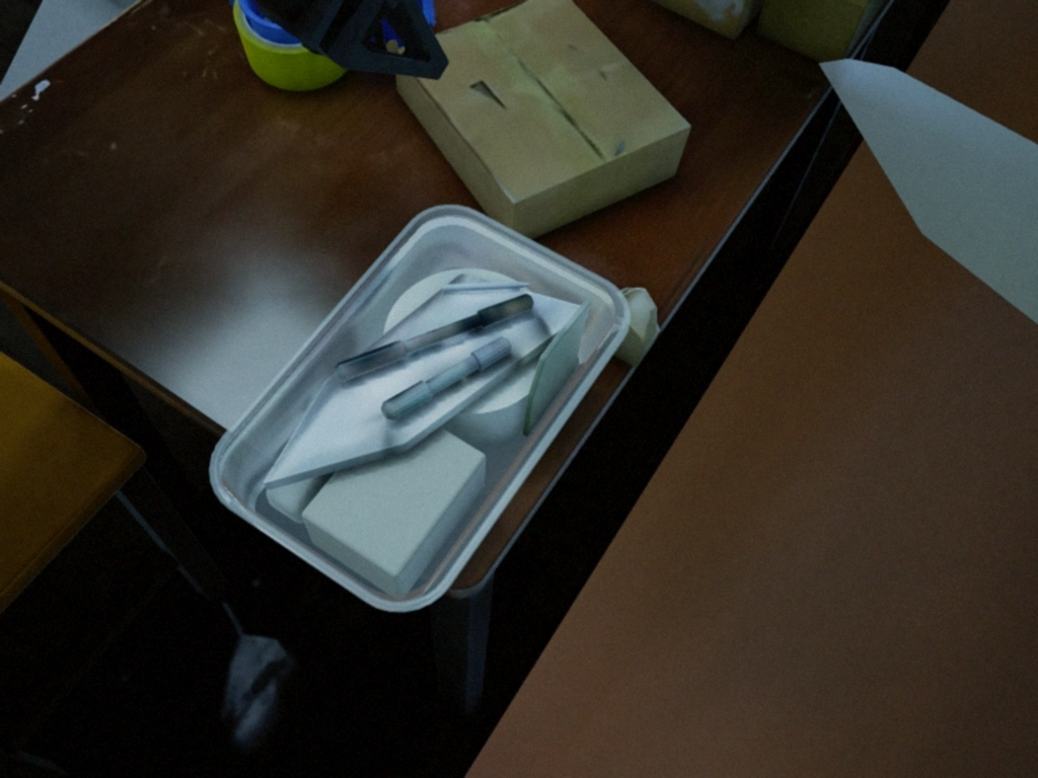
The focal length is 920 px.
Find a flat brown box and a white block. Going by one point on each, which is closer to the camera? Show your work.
Flat brown box: pixel (583, 113), depth ≈ 70.6 cm
White block: pixel (430, 490), depth ≈ 55.0 cm
Compare the depths: 55.0 < 70.6
Closer: white block
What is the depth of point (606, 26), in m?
0.834
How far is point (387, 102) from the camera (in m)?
0.773
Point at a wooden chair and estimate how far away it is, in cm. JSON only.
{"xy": [43, 471], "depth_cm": 91.6}
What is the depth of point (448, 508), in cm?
54.7
